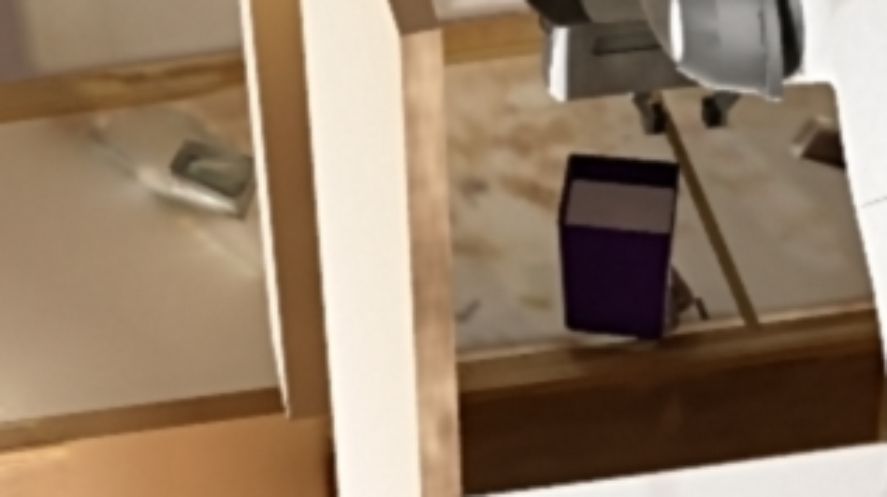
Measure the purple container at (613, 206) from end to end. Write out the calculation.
Physical span ≈ 11.8 cm
Endpoints: (605, 333), (621, 157)
Span in pixels = √((621 - 605)² + (333 - 157)²) = 177 px
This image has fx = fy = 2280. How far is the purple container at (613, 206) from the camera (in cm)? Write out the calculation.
Depth = focal length × physical span / span in pixels = 2280 × 11.8 / 177 = 152.0 cm
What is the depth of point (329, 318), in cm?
138.9
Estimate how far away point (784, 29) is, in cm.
100.1
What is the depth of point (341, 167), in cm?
118.3
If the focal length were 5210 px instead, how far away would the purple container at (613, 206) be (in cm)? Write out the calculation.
Depth = focal length × physical span / span in pixels = 5210 × 11.8 / 177 = 347.3 cm
